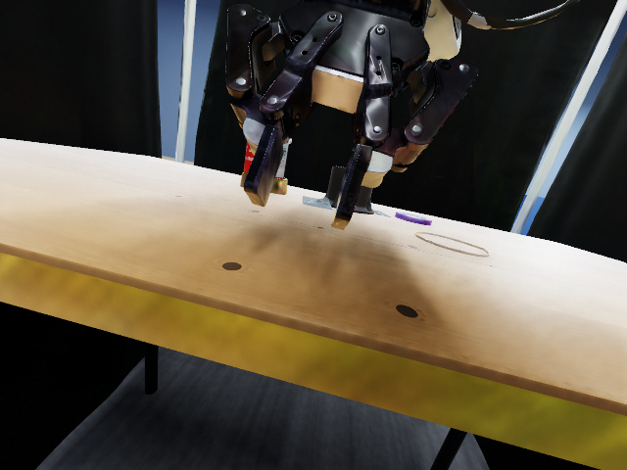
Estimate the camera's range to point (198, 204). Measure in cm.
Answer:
20.9 cm or so.
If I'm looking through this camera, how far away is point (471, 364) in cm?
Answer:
Around 7.2 cm.
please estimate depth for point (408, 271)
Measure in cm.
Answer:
Its depth is about 14.4 cm.
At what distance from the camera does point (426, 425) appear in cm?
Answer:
Somewhere near 93.8 cm.
